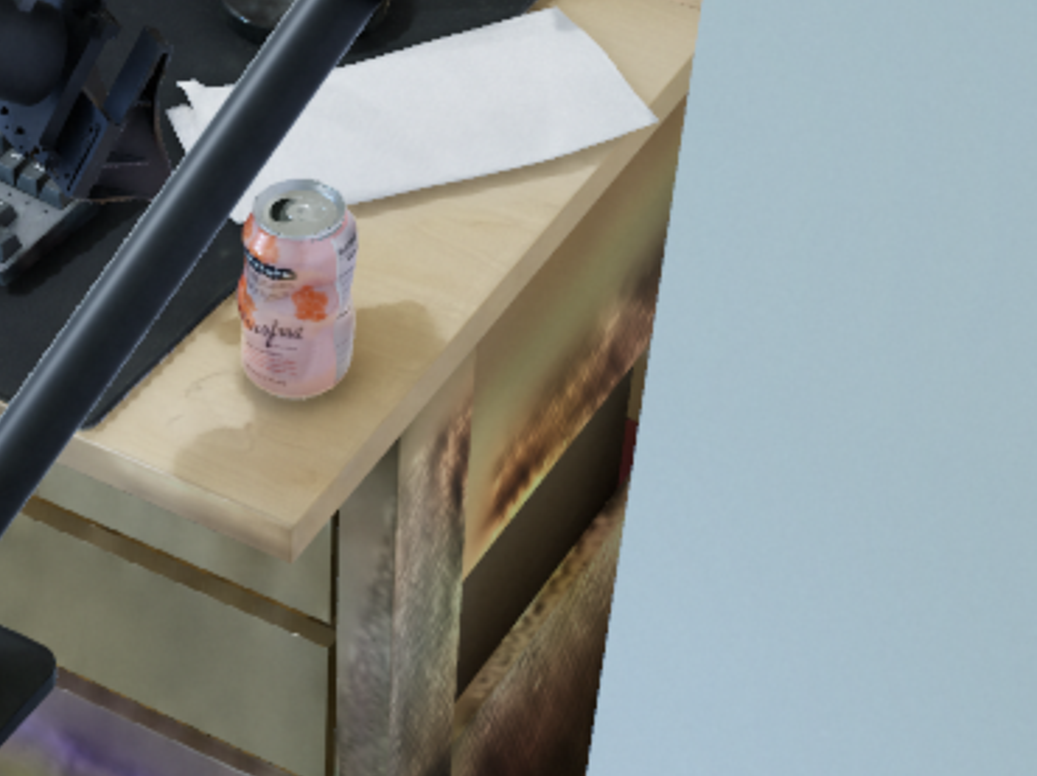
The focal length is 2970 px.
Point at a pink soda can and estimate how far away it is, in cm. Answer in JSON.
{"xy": [315, 343], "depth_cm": 174.4}
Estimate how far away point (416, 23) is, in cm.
201.4
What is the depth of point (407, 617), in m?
1.982
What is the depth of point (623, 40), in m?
2.009
